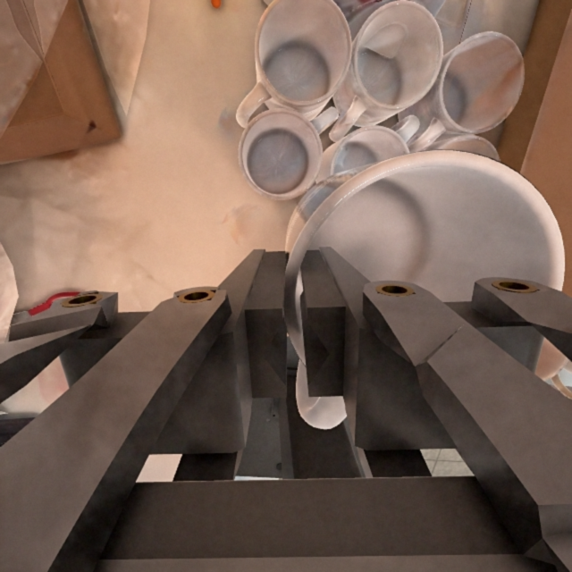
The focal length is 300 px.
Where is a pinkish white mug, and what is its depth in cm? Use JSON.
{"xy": [267, 167], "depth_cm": 36.2}
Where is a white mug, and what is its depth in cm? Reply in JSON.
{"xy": [362, 101], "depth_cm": 28.3}
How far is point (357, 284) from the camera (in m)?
0.068
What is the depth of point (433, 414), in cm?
5.0
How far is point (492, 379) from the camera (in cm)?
2.6
